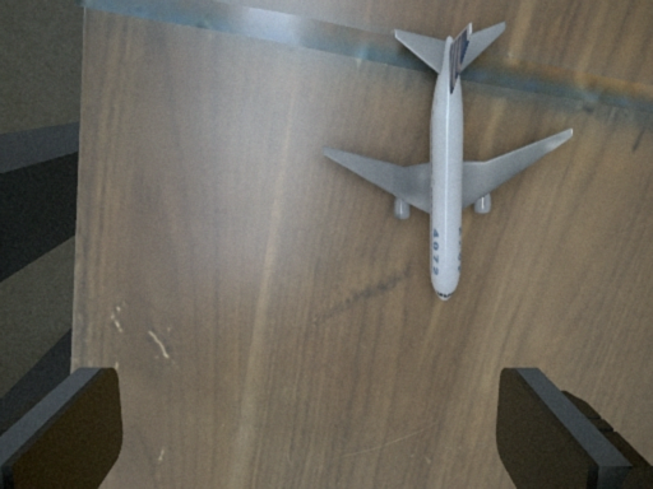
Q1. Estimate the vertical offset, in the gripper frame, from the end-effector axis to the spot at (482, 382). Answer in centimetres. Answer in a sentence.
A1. The up/down offset of the spot at (482, 382) from the tool axis, in the gripper's own frame, is 9.1 centimetres down.

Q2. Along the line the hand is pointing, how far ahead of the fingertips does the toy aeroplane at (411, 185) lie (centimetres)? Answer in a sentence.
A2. Only counting the approach direction, the toy aeroplane at (411, 185) is forward of the fingertip plane by 15.7 centimetres.

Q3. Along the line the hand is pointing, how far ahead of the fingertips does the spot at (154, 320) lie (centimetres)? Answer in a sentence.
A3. Only counting the approach direction, the spot at (154, 320) is forward of the fingertip plane by 17.6 centimetres.

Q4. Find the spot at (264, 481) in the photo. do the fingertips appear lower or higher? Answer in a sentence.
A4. In the photo, the fingertips appear higher than the spot at (264, 481).

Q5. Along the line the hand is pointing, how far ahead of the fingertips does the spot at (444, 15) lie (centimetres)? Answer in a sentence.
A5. Only counting the approach direction, the spot at (444, 15) is forward of the fingertip plane by 16.0 centimetres.

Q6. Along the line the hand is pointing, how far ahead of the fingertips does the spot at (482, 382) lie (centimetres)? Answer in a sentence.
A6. Only counting the approach direction, the spot at (482, 382) is forward of the fingertip plane by 18.8 centimetres.

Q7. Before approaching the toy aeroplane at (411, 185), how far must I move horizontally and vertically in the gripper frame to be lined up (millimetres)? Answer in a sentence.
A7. The alignment correction needed for the toy aeroplane at (411, 185) in the gripper frame is 49 millimetres right and 38 millimetres up.

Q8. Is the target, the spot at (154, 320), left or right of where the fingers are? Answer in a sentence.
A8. To reach the spot at (154, 320), the hand has to go left.

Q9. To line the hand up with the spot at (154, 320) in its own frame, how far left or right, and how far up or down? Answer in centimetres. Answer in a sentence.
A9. The alignment correction needed for the spot at (154, 320) in the gripper's frame is 10.0 centimetres left and 4.5 centimetres down.

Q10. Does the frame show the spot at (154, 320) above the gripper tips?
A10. Yes.

